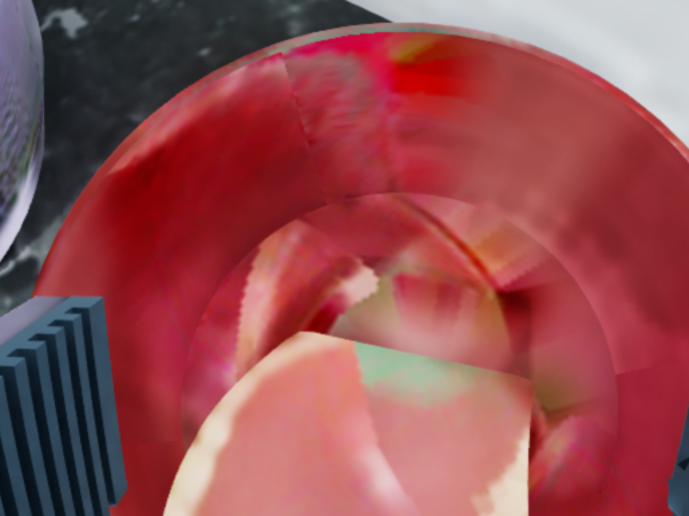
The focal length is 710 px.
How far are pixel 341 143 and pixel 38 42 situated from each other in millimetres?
59

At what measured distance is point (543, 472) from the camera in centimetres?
12.1

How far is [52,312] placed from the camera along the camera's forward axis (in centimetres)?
6.8

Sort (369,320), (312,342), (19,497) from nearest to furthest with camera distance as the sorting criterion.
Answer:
(19,497) < (312,342) < (369,320)

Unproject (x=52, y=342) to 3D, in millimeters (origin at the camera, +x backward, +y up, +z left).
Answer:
(-62, -7, 27)

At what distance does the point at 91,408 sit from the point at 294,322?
6.4 cm

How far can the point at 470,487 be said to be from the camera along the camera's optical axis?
0.097 m

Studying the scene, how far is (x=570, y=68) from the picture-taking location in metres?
0.100

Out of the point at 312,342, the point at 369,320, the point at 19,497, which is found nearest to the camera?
the point at 19,497

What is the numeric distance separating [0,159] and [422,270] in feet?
0.254

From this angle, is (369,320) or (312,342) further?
(369,320)

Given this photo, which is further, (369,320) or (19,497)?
(369,320)

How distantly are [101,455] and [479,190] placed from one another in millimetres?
85

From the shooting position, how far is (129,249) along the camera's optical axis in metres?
0.112

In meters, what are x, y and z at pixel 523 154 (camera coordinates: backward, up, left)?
(-0.121, 0.019, -0.031)

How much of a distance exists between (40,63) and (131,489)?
78 millimetres

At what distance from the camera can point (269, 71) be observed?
10.7 cm

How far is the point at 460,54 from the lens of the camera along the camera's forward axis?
4.19 inches

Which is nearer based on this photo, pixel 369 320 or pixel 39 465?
pixel 39 465

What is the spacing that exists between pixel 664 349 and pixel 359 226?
61mm

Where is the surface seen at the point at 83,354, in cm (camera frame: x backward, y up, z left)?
(-6.8, -0.9, 2.7)

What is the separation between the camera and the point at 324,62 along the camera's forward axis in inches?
4.26

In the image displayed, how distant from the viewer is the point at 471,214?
0.134 m
